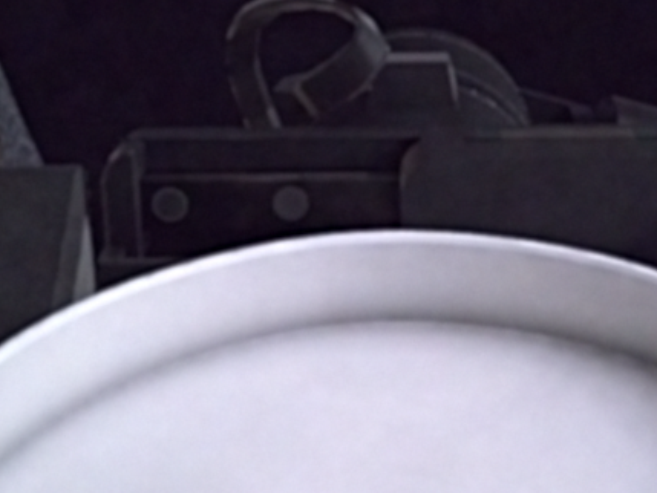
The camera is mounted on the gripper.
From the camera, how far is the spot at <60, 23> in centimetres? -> 186.6 centimeters
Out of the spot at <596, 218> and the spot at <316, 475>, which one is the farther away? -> the spot at <596, 218>
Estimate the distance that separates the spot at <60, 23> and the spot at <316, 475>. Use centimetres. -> 183.9 centimeters
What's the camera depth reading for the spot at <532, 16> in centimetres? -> 173.5 centimeters
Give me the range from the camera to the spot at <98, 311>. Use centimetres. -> 9.4 centimeters
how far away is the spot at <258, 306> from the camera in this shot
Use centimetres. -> 10.2 centimeters
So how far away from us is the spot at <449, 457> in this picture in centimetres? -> 8.9 centimeters
